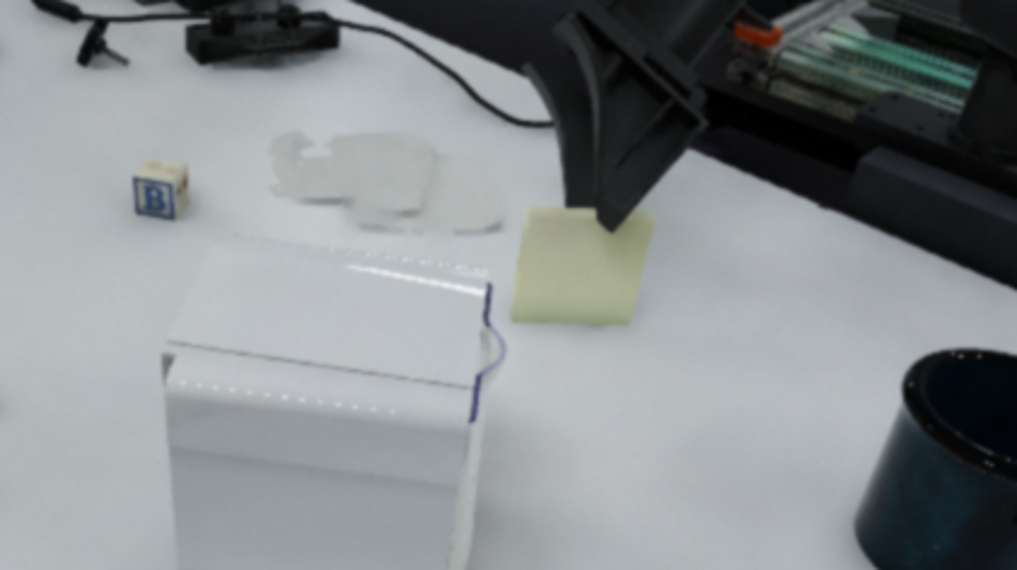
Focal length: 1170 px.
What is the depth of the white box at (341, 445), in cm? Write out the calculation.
Real span ≈ 12.2 cm
Endpoints: (167, 420), (478, 465)
Span in pixels = √((478 − 167)² + (465 − 420)²) = 314 px
Distance = focal length × real span / span in pixels = 1170 × 12.2 / 314 = 45.5 cm
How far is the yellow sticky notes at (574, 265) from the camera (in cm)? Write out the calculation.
Real span ≈ 8.0 cm
Endpoints: (517, 264), (644, 268)
Span in pixels = √((644 − 517)² + (268 − 264)²) = 127 px
Distance = focal length × real span / span in pixels = 1170 × 8.0 / 127 = 73.7 cm
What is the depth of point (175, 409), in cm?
44.6
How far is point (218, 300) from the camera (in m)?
0.48
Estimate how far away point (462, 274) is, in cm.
51.4
